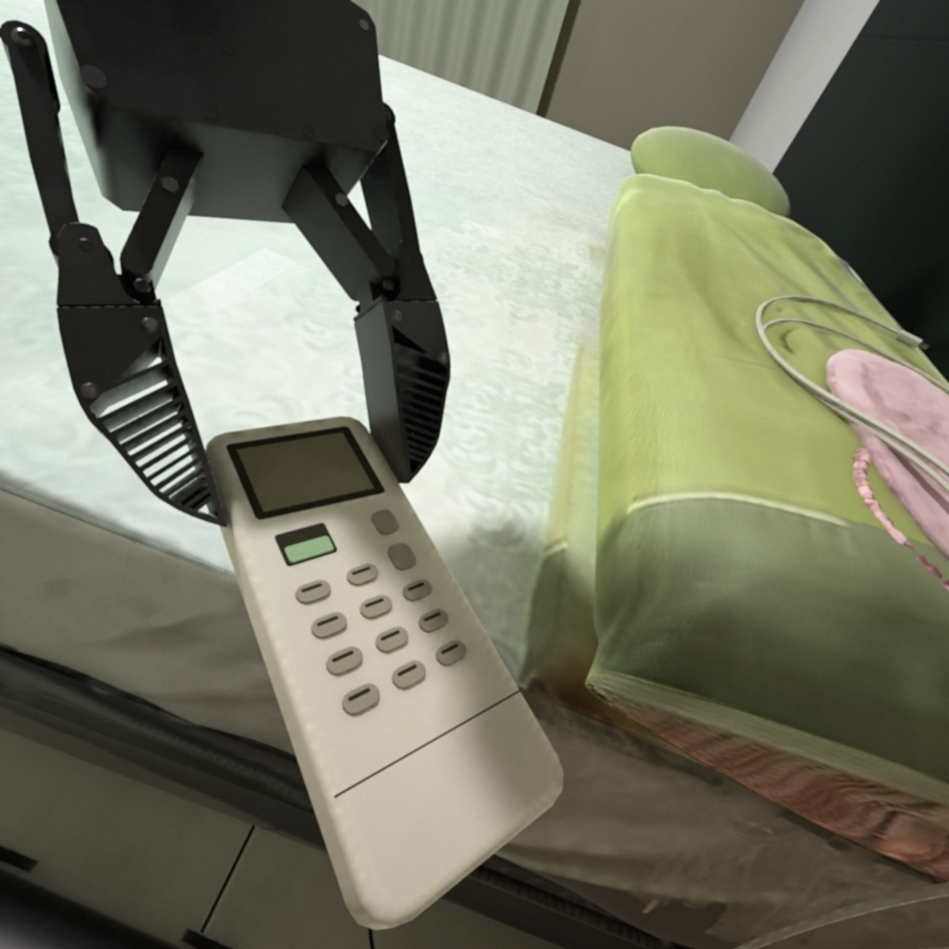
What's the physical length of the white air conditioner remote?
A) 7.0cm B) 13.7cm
B) 13.7cm
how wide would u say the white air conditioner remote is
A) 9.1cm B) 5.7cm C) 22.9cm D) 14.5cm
B) 5.7cm
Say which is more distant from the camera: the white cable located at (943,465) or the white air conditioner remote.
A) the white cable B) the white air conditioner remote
A) the white cable
